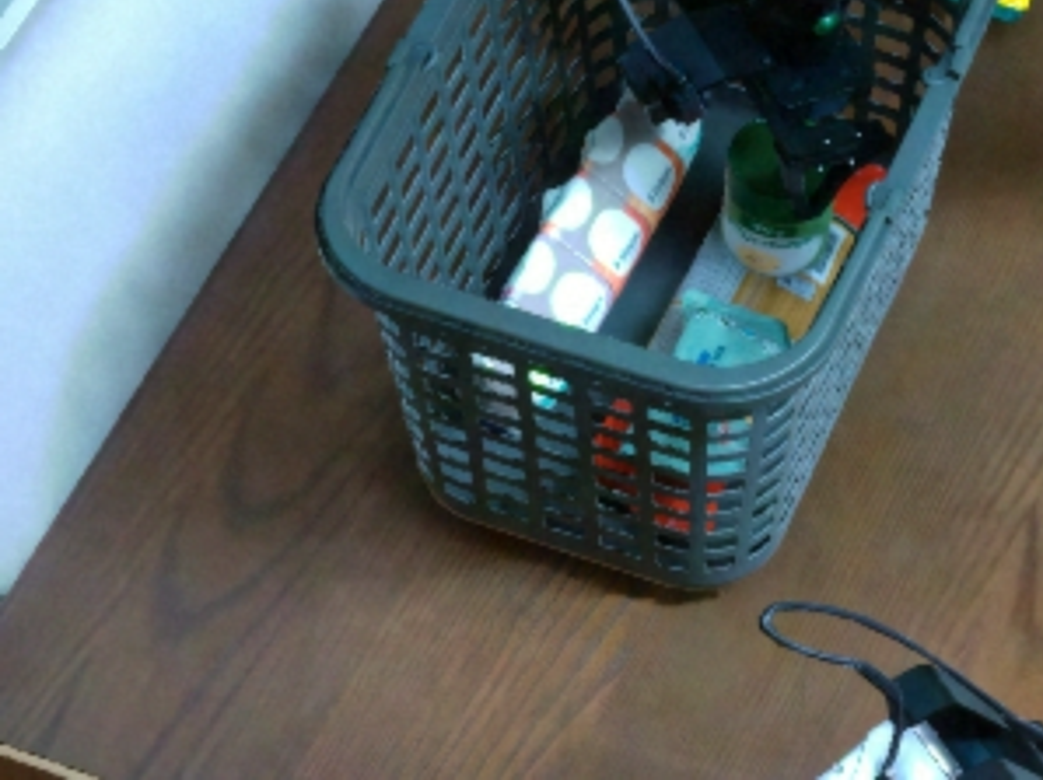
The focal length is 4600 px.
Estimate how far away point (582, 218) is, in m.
2.768
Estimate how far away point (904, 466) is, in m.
2.770
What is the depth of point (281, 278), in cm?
284.5
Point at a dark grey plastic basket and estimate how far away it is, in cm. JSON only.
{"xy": [561, 459], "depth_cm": 260.0}
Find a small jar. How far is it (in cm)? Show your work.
Pixel: (810, 239)
Edge pixels: (721, 225), (825, 245)
Span in the image = √((825 - 721)² + (245 - 225)²) = 106 px
Actual span ≈ 6.4 cm
Depth = focal length · actual span / span in the image = 4600 · 6.4 / 106 = 277.7 cm
